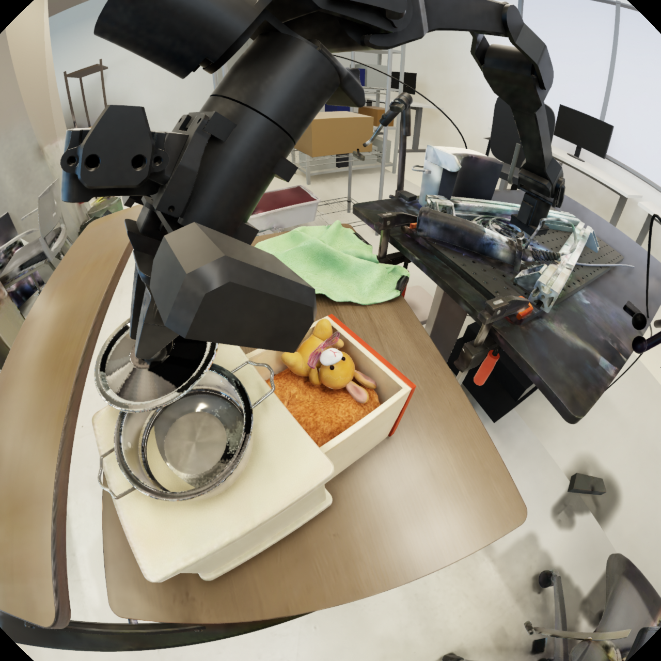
Euclidean the silver metal pot at [216, 447]–the spot at [309, 467] (centimeters) = 6.5
the silver metal pot at [216, 447] camera depth (centimeters) = 18.8
range to the spot at [309, 467] (centimeters) = 18.1
estimated depth of the spot at [439, 519] (centimeters) = 24.5
farther of the spot at [184, 371] and the spot at [472, 479] = spot at [472, 479]
the spot at [342, 342] camera depth (centimeters) = 27.6
